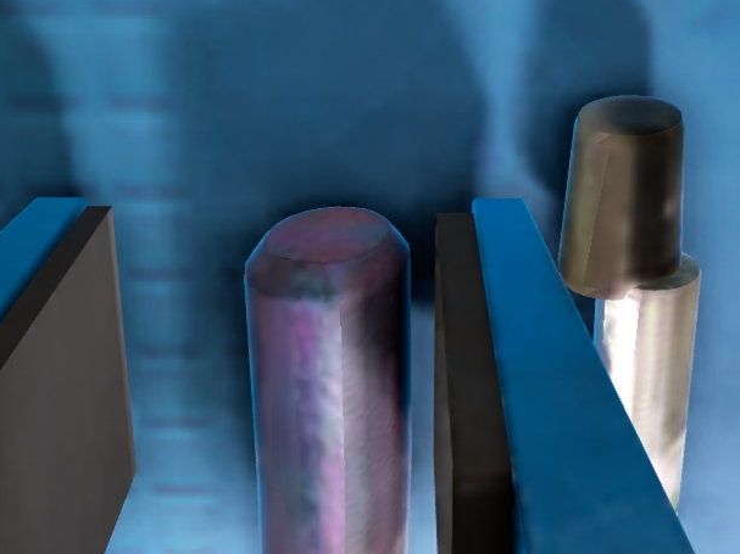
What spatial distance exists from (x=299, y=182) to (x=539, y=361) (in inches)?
1.56

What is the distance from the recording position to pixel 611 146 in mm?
95

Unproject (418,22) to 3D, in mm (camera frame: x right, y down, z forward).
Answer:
(4, -20, 99)

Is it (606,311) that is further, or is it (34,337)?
(606,311)

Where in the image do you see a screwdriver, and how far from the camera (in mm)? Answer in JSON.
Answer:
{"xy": [318, 342], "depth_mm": 96}

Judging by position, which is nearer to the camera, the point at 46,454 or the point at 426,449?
the point at 46,454

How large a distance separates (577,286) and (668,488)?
2.2cm

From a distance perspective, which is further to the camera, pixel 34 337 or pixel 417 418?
pixel 417 418

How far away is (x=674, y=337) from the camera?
0.332 ft

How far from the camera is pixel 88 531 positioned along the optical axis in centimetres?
9.2

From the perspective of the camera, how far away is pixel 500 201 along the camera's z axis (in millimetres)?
99

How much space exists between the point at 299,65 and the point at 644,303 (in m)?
0.03

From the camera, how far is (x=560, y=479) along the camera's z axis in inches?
2.37

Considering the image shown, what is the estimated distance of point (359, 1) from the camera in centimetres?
9.9

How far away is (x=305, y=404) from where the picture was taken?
0.10 meters

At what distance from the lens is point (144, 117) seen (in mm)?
104

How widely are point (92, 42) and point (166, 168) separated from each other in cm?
1.2

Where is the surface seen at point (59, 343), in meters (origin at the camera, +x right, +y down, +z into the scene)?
(-0.021, 0.004, 0.085)
